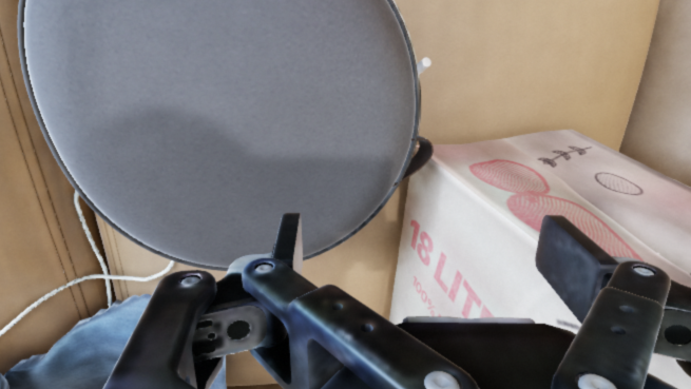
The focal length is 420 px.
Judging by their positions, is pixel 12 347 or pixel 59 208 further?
pixel 12 347

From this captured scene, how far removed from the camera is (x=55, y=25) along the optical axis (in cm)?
21.6

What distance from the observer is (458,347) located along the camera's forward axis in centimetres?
8.7

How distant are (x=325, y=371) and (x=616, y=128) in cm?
50.4

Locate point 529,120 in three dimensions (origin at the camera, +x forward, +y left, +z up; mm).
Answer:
(425, -182, 73)

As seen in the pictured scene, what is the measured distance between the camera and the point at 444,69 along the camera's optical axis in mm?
383

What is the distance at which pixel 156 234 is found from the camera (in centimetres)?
27.6

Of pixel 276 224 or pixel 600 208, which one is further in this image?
pixel 600 208

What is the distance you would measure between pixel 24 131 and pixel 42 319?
7.26 inches

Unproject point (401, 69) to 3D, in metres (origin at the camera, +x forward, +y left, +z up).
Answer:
(0.272, -0.036, 0.080)

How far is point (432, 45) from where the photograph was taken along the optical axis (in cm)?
37.5

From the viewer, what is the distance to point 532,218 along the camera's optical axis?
279 millimetres

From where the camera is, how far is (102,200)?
259 mm

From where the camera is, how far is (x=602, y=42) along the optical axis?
0.426 meters

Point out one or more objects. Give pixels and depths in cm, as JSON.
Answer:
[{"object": "white cable", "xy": [60, 288], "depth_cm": 39.4}]

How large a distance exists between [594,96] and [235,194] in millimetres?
384

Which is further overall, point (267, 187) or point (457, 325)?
point (267, 187)

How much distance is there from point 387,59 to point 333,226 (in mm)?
120
